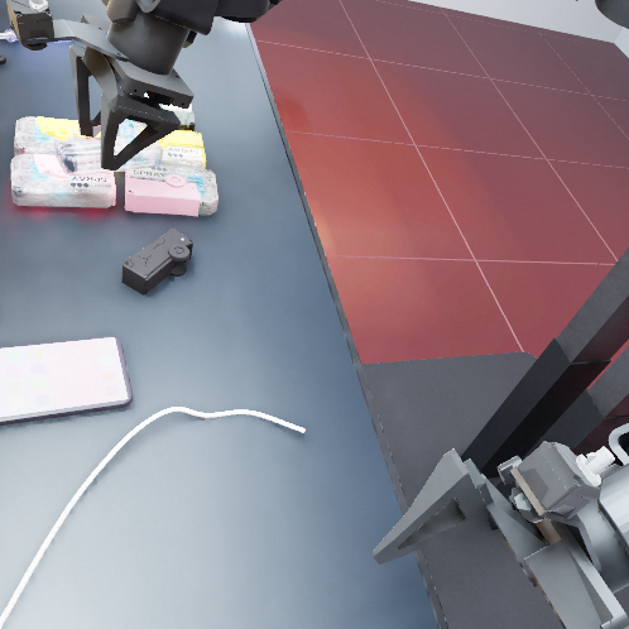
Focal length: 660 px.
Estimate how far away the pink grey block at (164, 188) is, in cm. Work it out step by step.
Physical span ≈ 9.1 cm
Opposite edges: (125, 186), (217, 192)
Span in the image = √((217 − 125)² + (192 − 186)²) = 92 px
Distance = focal length × physical span ÷ span in the image = 660 × 9.1 ÷ 92 = 65.3 cm
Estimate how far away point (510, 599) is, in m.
1.069
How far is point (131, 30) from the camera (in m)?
0.531
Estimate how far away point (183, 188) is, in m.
0.683
